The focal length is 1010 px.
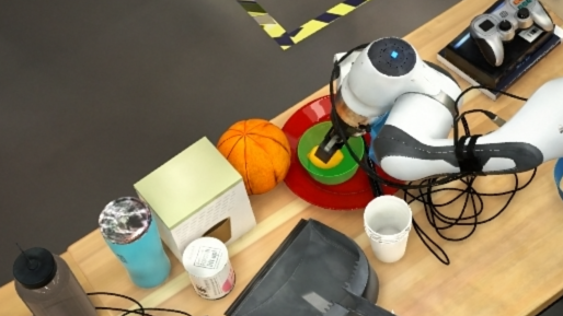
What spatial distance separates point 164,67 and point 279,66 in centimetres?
38.0

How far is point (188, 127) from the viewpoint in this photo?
3.141m

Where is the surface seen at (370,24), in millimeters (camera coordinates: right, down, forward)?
(292, -436, 3299)

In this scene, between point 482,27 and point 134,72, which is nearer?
point 482,27

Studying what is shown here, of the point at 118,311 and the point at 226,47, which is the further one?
the point at 226,47

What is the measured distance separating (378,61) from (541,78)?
0.552m

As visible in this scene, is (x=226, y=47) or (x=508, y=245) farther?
(x=226, y=47)

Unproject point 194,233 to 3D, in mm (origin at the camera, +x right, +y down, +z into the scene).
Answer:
(-146, 127, 1687)

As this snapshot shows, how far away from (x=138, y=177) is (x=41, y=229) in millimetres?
324

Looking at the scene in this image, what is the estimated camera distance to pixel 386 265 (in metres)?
1.722

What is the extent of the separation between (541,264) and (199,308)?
585 mm

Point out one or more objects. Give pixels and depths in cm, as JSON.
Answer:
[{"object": "box", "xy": [220, 199], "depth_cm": 167.1}, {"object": "tumbler", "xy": [135, 248], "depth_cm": 162.0}, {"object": "stack white cups", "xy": [390, 222], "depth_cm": 172.2}, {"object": "gray dustpan", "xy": [335, 291], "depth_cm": 170.1}, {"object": "silver gamepad", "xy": [510, 13], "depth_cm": 185.9}, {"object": "white can", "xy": [209, 278], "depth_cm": 165.8}]

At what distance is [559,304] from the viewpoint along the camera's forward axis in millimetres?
2679

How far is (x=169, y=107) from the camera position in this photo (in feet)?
10.491

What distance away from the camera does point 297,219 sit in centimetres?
179.3

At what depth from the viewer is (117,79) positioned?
3.297 metres

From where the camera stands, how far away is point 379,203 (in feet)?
5.510

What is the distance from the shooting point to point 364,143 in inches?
72.01
